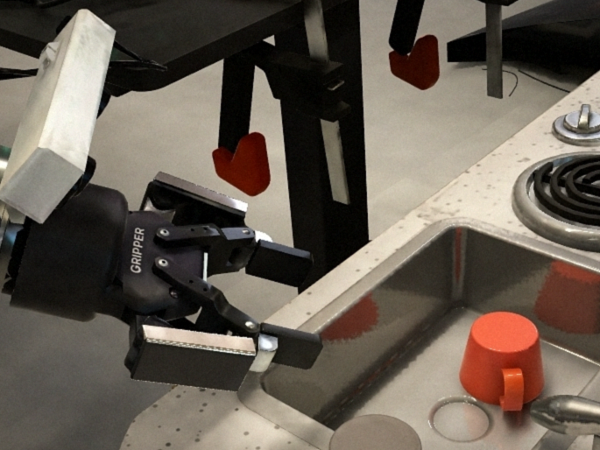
### Pixel x=575, y=426 closer than 100 cm to the lens? (Y/N)
Y

### Which one is farther, camera-wise: the stove knob at x=591, y=124 or the tap lever at x=555, y=417?
stove knob

### When you look at this picture and think about how far things are from the camera, which would you say is nearer, pixel x=345, y=69 or the orange cup at x=502, y=362?
orange cup at x=502, y=362

### Say how far the stove knob at x=591, y=124 is from the orange cup at x=502, y=362. In cm, please.
27.8

### So how far is pixel x=568, y=260 from the tap lever at x=555, y=417? In cm, please.
19.0

### Is pixel x=483, y=105 further away from the camera than pixel x=561, y=393? (Y/N)
Y

### how far is it pixel x=561, y=393 to pixel x=109, y=144
In cm, please.
163.0

### Can you measure pixel x=345, y=364 to pixel x=575, y=426? In cm, please.
19.1

